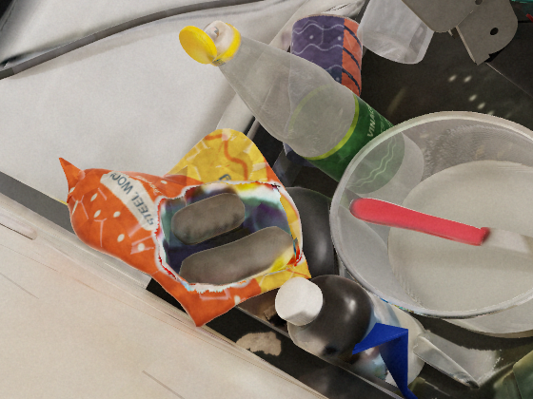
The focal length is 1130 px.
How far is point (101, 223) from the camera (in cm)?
77.1
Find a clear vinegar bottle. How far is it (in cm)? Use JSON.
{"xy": [334, 137], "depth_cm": 85.6}
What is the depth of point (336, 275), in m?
0.84
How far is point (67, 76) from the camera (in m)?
0.97
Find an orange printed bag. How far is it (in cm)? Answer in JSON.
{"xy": [192, 241], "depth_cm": 79.7}
